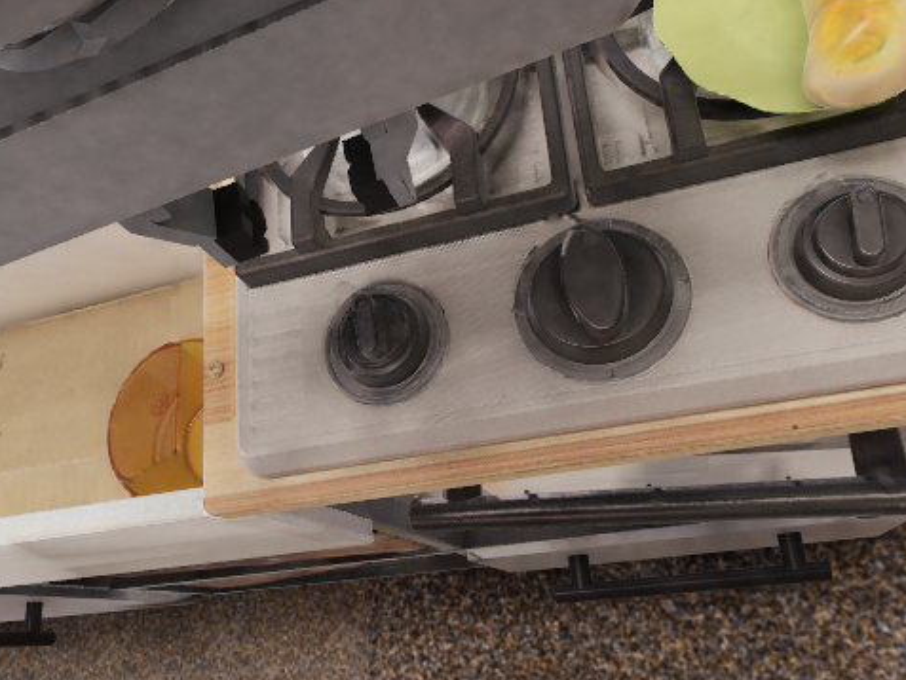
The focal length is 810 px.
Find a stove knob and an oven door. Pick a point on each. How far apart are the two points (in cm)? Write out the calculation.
Stove knob: pixel (371, 337), depth ~ 28.3 cm
Oven door: pixel (794, 534), depth ~ 59.9 cm
Difference across the image ~ 33.1 cm
Depth difference = 59.9 - 28.3 = 31.6 cm
Total distance = sqrt(difference across the image**2 + depth difference**2) = sqrt(33.1**2 + 31.6**2) = 45.8 cm
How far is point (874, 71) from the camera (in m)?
0.223
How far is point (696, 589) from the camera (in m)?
0.614
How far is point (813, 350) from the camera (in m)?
0.251
